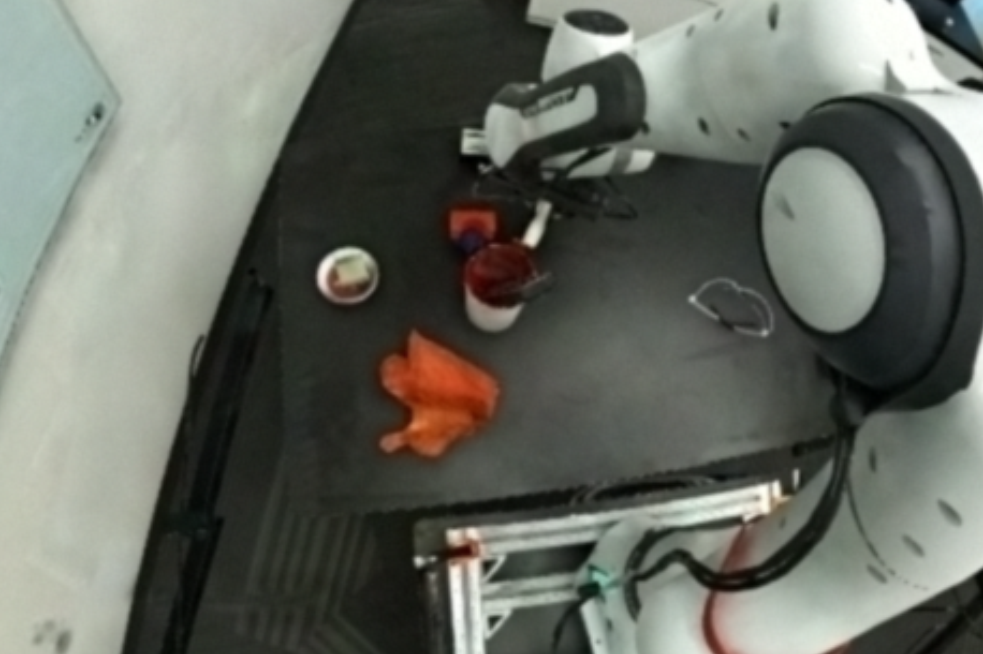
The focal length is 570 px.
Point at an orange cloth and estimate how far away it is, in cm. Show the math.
Pixel: (438, 412)
Opposite edges: (382, 380), (471, 432)
Span in pixels = √((471 - 382)² + (432 - 380)²) = 103 px
True span ≈ 13.6 cm
Distance = focal length · true span / span in pixels = 570 · 13.6 / 103 = 75.3 cm
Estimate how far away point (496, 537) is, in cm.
72.2
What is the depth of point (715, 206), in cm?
87.0
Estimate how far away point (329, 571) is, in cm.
147.0
